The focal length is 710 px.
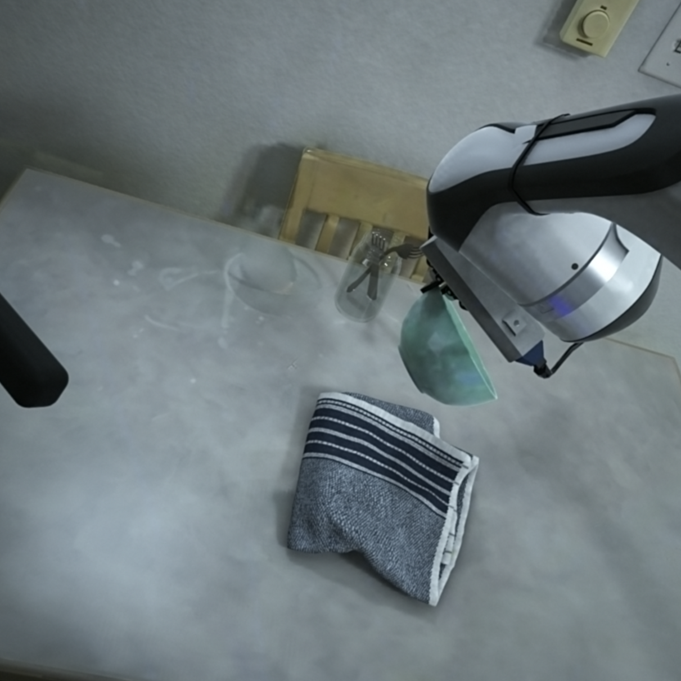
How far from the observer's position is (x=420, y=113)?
122.9cm

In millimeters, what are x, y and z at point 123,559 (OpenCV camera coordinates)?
(-234, 236, 766)

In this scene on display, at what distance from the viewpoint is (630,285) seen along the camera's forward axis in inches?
19.79

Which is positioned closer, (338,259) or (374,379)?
(374,379)

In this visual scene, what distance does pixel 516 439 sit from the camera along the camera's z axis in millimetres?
1072

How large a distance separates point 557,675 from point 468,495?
0.773ft

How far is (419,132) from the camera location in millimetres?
1252

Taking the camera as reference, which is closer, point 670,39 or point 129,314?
point 129,314

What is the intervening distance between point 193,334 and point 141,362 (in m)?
0.092

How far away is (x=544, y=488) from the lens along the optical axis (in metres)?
1.022

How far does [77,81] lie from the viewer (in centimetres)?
126.6

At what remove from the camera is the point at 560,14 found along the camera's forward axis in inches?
43.00

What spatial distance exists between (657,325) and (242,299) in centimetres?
89.9

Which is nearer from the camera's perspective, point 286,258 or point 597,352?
point 286,258

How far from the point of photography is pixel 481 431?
1061 millimetres

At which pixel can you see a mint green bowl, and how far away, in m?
[435, 361], 0.767 m

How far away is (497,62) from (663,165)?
0.904 metres

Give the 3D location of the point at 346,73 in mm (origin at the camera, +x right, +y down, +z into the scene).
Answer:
(10, -446, 1196)
